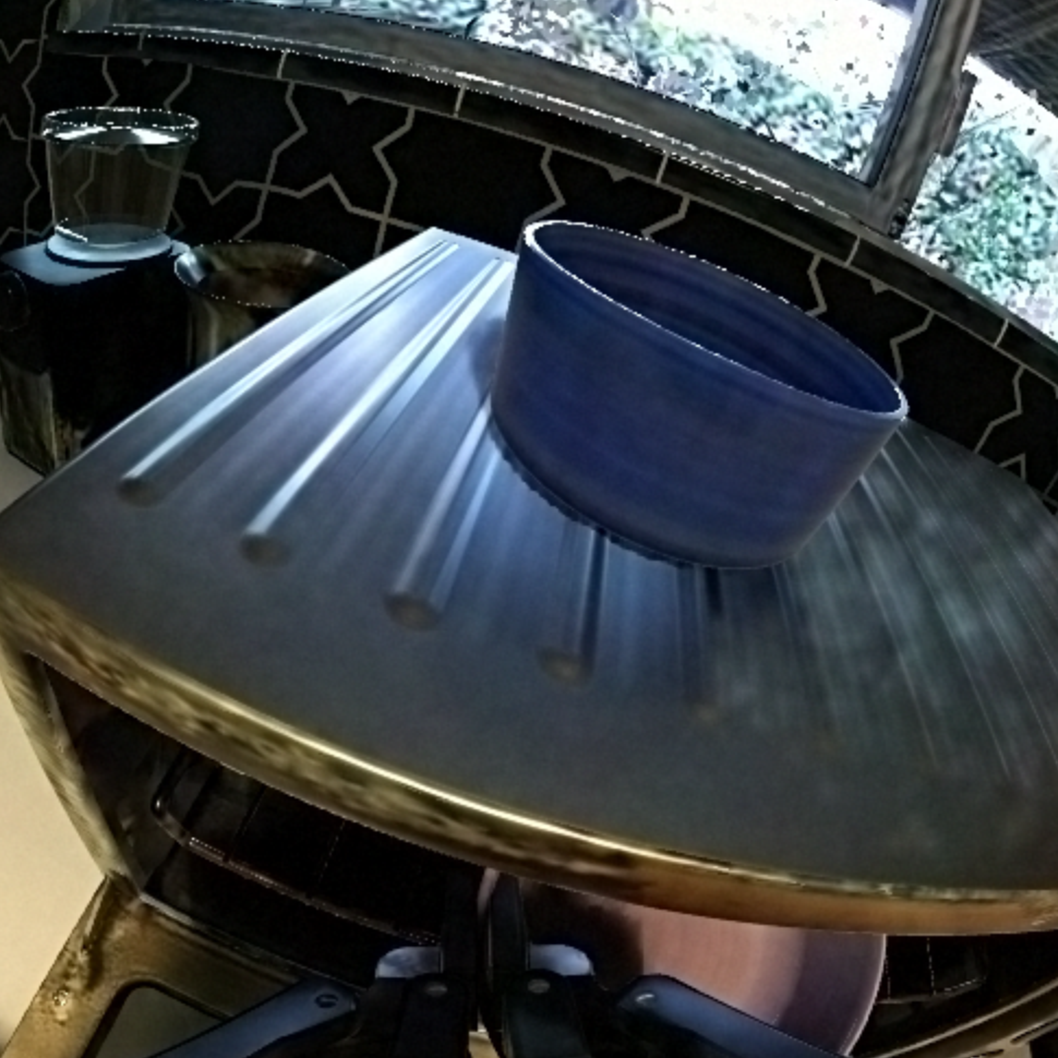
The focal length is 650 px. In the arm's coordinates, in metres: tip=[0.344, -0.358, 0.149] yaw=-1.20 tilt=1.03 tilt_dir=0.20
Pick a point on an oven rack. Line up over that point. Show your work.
Oven rack: at (334, 906)
Going straight down, the gripper lands at: (404, 975)
Offset right in the picture ≈ -0.033 m
Offset up in the picture ≈ 0.002 m
Picture right, in the arm's axes = (cos(yaw), sin(yaw)) = (cos(-1.20), sin(-1.20)) = (0.362, -0.932)
Picture up, in the arm's axes = (-sin(yaw), cos(yaw)) = (0.932, 0.362)
Move = offset right × picture right + offset up × picture up = -0.033 × (0.362, -0.932) + 0.002 × (0.932, 0.362) = (-0.010, 0.031) m
Goal = tip + move = (0.344, -0.358) + (-0.010, 0.031) = (0.334, -0.327) m
Distance to move = √((-0.010)² + 0.031²) = 0.033 m
Lined up already (within 0.02 m)? 0.033 ≥ 0.02, so no
